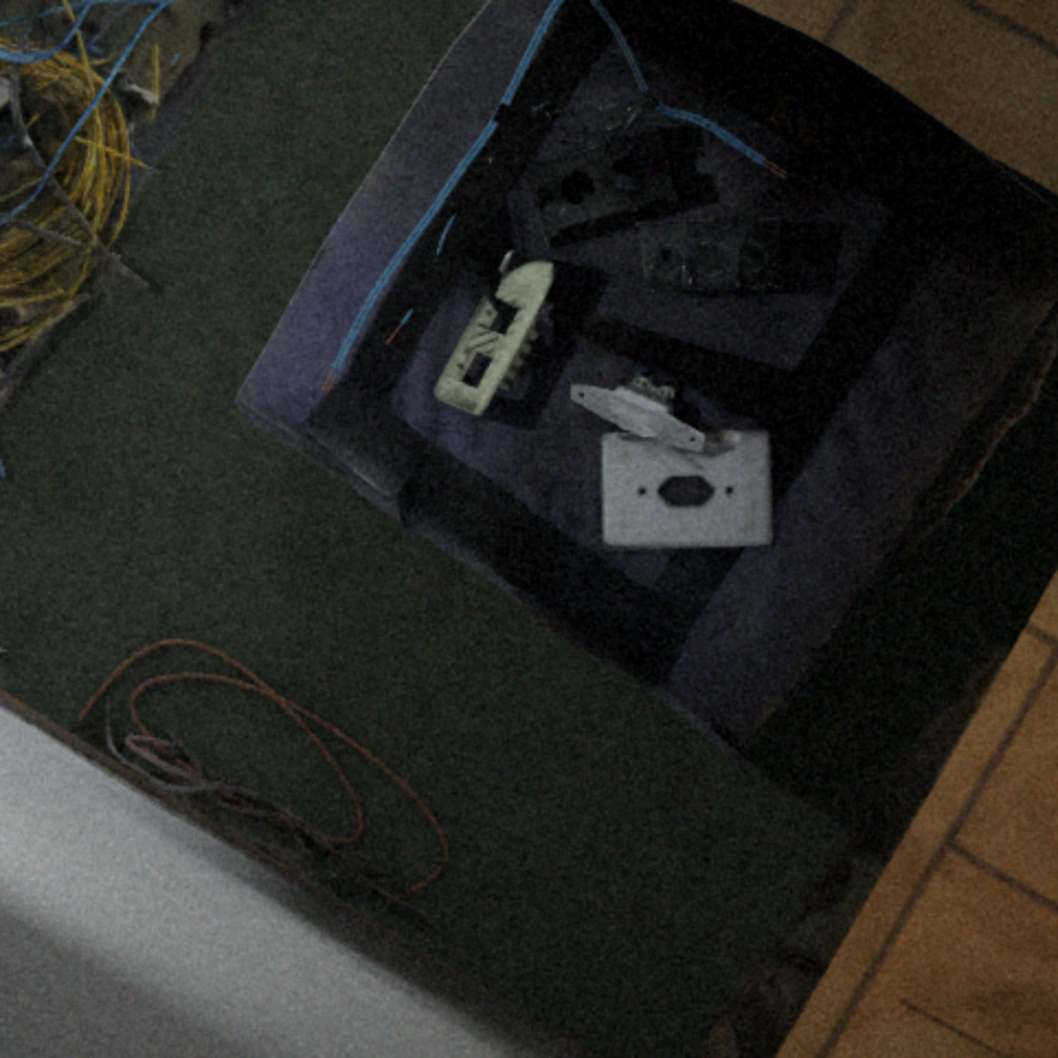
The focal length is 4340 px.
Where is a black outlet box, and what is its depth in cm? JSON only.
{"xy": [690, 242], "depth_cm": 299.3}
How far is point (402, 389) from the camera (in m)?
3.061
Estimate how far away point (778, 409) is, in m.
3.038
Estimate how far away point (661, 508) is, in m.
3.035
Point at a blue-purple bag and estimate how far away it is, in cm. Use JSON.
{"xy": [876, 284], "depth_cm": 303.8}
